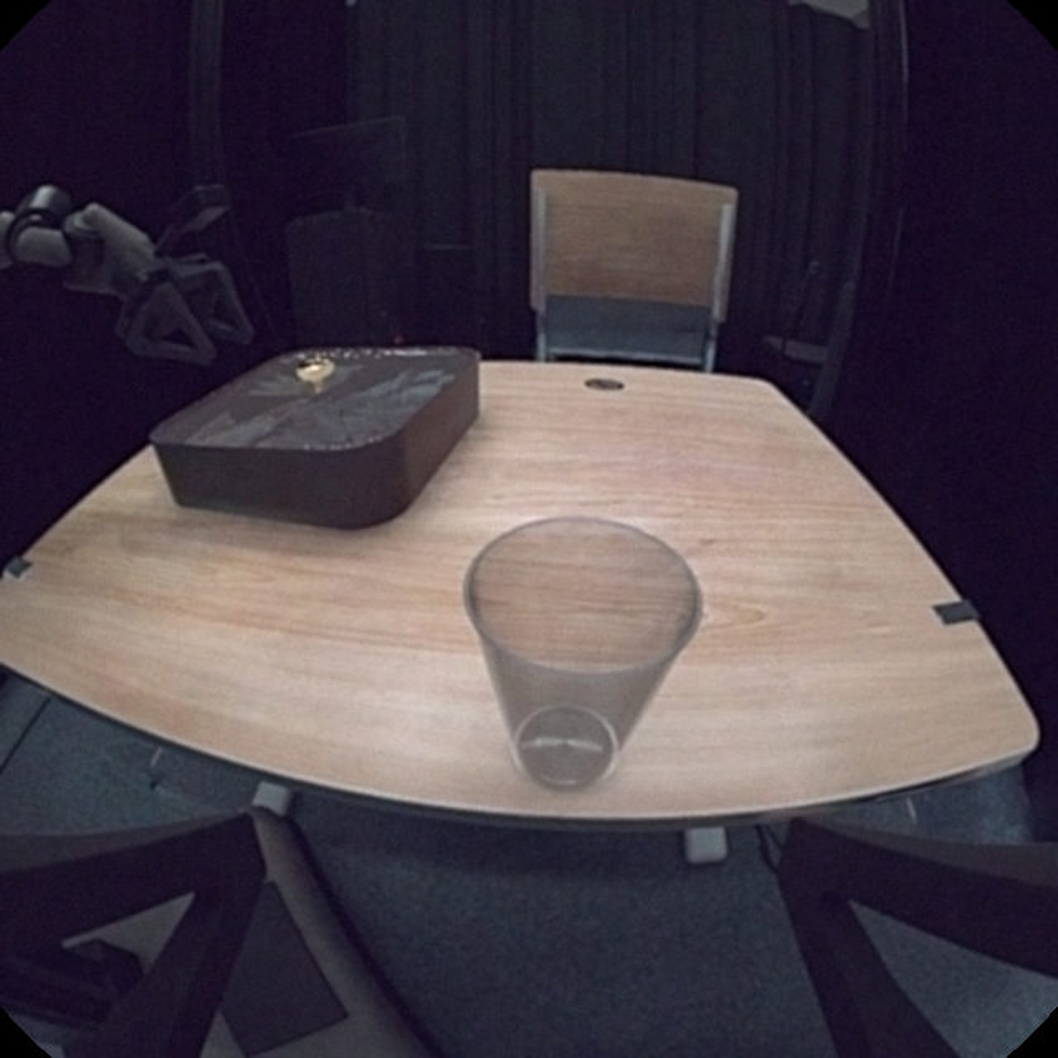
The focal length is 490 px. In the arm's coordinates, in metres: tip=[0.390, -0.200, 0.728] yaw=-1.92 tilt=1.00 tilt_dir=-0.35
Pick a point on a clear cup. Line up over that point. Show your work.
Clear cup: pixel (595, 614)
Spot straight below the gripper: (526, 987)
Error right in the picture ≈ 0.028 m
Error up in the picture ≈ 0.114 m
Picture right, in the arm's axes = (cos(yaw), sin(yaw)) = (cos(-1.92), sin(-1.92)) = (-0.342, -0.940)
Picture up, in the arm's axes = (-sin(yaw), cos(yaw)) = (0.940, -0.342)
Move = error right × picture right + error up × picture up = 0.028 × (-0.342, -0.940) + 0.114 × (0.940, -0.342) = (0.098, -0.065) m
Target = tip + move = (0.390, -0.200) + (0.098, -0.065) = (0.488, -0.265) m
Length of the move = √(0.098² + (-0.065)²) = 0.118 m
Lined up already (within 0.02 m)? 0.118 ≥ 0.02, so no
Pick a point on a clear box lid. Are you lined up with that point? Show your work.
Clear box lid: pixel (308, 414)
Spot straight below the gripper: (526, 987)
Error right in the picture ≈ -0.174 m
Error up in the picture ≈ 0.324 m
Picture right, in the arm's axes = (cos(yaw), sin(yaw)) = (cos(-1.92), sin(-1.92)) = (-0.342, -0.940)
Picture up, in the arm's axes = (-sin(yaw), cos(yaw)) = (0.940, -0.342)
Move = error right × picture right + error up × picture up = -0.174 × (-0.342, -0.940) + 0.324 × (0.940, -0.342) = (0.364, 0.053) m
Target = tip + move = (0.390, -0.200) + (0.364, 0.053) = (0.754, -0.147) m
Length of the move = √(0.364² + 0.053²) = 0.368 m
Lined up (within 0.02 m)? 0.368 ≥ 0.02, so no
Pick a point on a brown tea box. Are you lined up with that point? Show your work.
Brown tea box: pixel (354, 485)
Spot straight below the gripper: (526, 987)
Error right in the picture ≈ -0.111 m
Error up in the picture ≈ 0.245 m
Picture right, in the arm's axes = (cos(yaw), sin(yaw)) = (cos(-1.92), sin(-1.92)) = (-0.342, -0.940)
Picture up, in the arm's axes = (-sin(yaw), cos(yaw)) = (0.940, -0.342)
Move = error right × picture right + error up × picture up = -0.111 × (-0.342, -0.940) + 0.245 × (0.940, -0.342) = (0.268, 0.021) m
Target = tip + move = (0.390, -0.200) + (0.268, 0.021) = (0.658, -0.179) m
Length of the move = √(0.268² + 0.021²) = 0.269 m
Lined up (within 0.02 m)? 0.269 ≥ 0.02, so no
